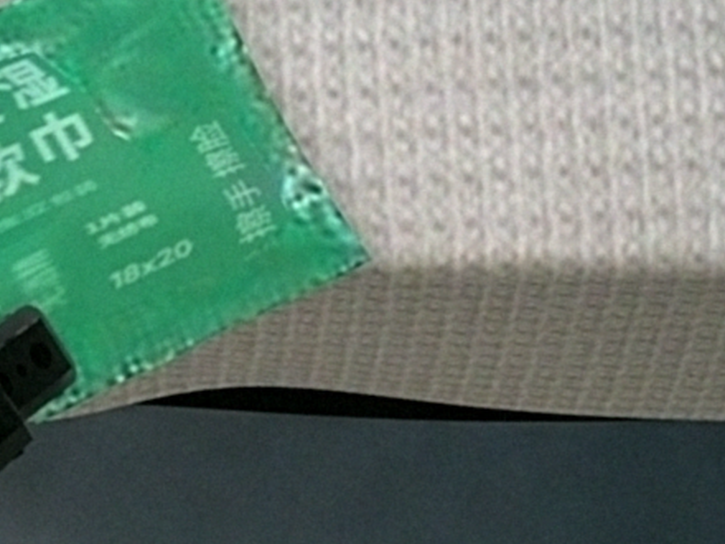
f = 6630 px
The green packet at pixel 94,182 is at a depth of 1.63 m.
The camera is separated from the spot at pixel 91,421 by 2.35 m.
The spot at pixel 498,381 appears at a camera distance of 1.75 m.
